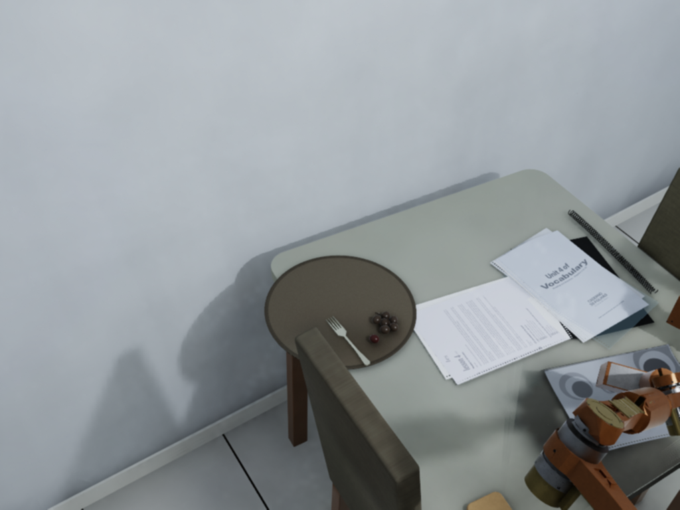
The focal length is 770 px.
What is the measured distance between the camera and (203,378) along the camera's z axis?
2.144 meters

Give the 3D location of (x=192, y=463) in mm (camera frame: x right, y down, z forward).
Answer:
(-440, 619, 2283)

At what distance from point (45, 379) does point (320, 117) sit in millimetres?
886

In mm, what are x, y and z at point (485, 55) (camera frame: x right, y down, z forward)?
(379, -521, 2003)

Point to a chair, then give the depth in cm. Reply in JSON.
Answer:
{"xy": [362, 476], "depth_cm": 140.5}

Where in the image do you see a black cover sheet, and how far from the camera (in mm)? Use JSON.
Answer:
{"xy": [585, 244], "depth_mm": 1917}

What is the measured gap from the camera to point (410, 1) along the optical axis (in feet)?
5.701

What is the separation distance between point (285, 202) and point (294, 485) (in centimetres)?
87.4

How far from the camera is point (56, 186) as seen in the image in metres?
1.494

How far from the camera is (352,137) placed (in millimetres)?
1899

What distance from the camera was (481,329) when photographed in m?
1.699

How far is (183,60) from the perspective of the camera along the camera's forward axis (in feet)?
4.880

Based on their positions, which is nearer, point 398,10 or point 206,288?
point 398,10

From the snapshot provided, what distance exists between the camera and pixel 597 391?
5.209 ft

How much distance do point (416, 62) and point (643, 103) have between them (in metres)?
1.166

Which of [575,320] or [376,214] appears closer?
[575,320]

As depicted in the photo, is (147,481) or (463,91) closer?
(463,91)

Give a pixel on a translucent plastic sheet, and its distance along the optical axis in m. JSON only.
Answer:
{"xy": [611, 337], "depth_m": 1.698}

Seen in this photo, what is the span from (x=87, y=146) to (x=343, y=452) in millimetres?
768

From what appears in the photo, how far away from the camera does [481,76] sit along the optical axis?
2.047m
